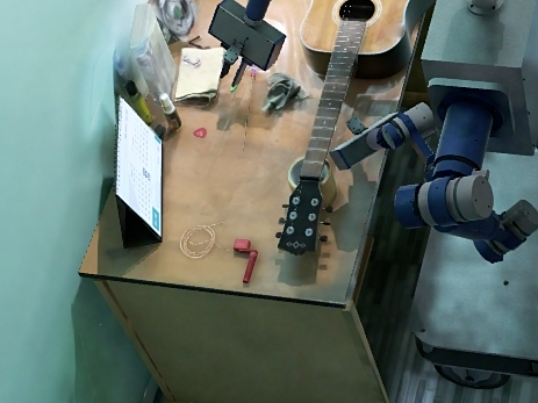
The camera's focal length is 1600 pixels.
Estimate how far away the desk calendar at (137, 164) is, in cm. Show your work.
Real size ≈ 27.6 cm
Edge pixels: (137, 114), (137, 246)
Apparent size = 246 − 114 = 132 px
Depth = focal length × real size ÷ apparent size = 1600 × 27.6 ÷ 132 = 334.5 cm
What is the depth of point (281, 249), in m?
3.18
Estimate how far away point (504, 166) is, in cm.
362.6
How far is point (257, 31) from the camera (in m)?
3.35
